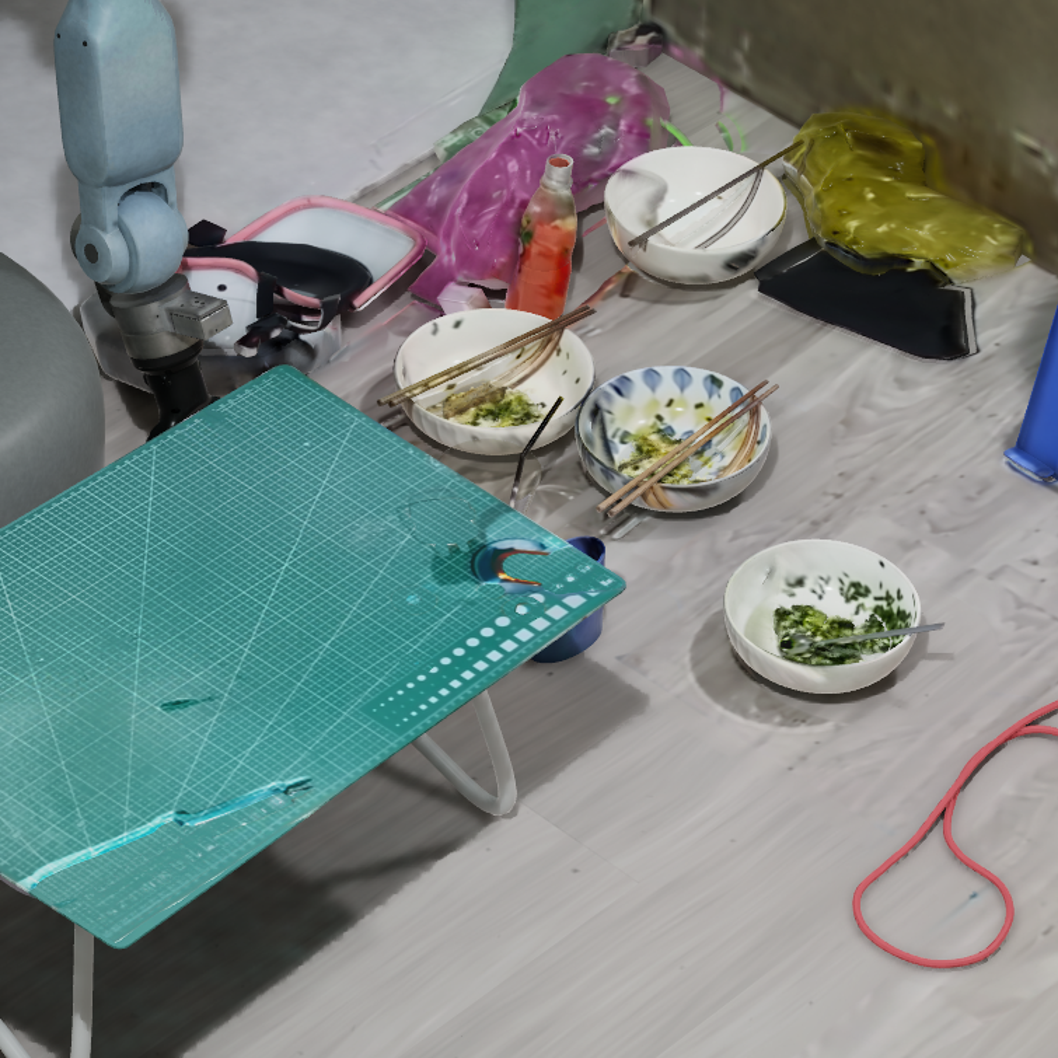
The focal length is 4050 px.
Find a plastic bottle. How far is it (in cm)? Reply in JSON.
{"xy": [541, 231], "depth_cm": 410.0}
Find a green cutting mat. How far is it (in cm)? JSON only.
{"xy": [275, 543], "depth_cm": 341.4}
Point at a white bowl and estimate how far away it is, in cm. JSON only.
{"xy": [816, 566], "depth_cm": 382.7}
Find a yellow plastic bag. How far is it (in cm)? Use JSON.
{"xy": [830, 173], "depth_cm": 428.0}
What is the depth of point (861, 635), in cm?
374.7
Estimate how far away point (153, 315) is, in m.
3.739
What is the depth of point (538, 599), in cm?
337.5
